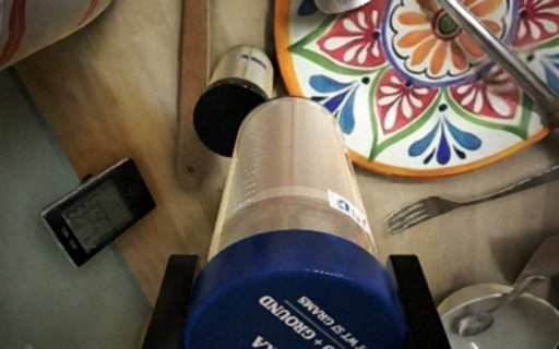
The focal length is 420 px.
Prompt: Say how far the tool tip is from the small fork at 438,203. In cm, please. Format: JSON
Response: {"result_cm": 33.8}

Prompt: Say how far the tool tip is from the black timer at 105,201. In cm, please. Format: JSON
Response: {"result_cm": 29.9}

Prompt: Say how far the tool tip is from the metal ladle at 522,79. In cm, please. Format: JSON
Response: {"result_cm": 29.8}

